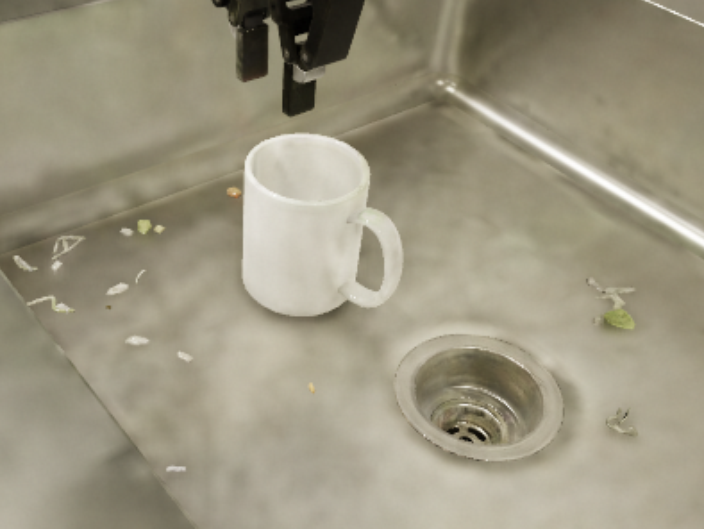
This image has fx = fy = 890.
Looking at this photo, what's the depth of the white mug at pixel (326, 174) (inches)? 25.3 inches
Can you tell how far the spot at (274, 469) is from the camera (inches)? 20.8 inches
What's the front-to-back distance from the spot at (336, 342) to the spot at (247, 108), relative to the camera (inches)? 5.4 inches
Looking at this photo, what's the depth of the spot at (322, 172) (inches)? 25.3 inches
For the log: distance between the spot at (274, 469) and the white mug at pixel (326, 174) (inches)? 8.7 inches
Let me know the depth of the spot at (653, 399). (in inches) 23.7 inches
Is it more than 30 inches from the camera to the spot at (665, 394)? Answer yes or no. No
